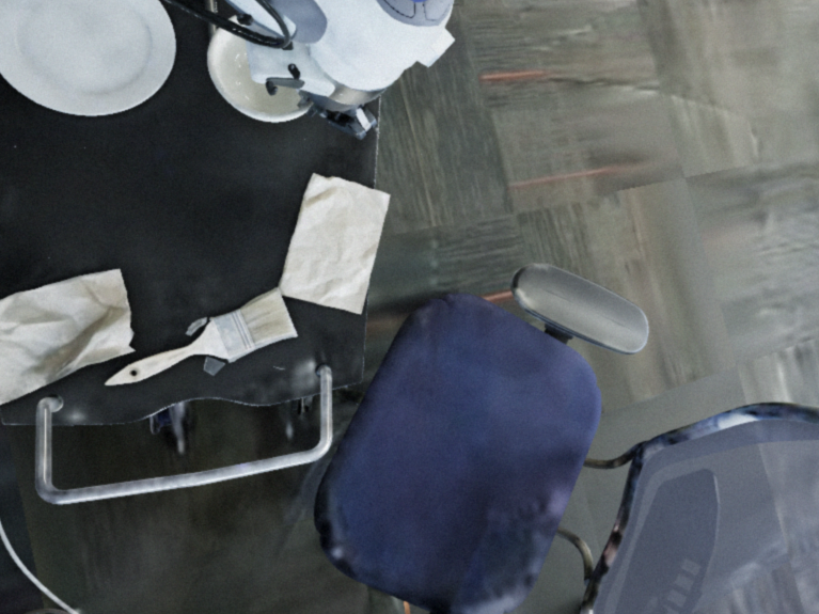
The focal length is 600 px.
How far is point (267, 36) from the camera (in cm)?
47.0
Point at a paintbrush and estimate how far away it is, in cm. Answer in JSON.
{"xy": [250, 326], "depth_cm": 71.6}
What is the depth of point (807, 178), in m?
2.063
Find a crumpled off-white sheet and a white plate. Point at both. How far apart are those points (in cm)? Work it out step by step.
Crumpled off-white sheet: at (46, 347), depth ~ 65.4 cm
White plate: at (96, 29), depth ~ 71.2 cm
Difference in the image plane ~ 37.3 cm
Depth difference = 71.2 - 65.4 = 5.8 cm
Distance = sqrt(difference in the image plane**2 + depth difference**2) = sqrt(37.3**2 + 5.8**2) = 37.7 cm
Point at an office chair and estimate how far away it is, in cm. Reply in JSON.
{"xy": [709, 547], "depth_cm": 90.8}
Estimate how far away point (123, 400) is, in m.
0.674
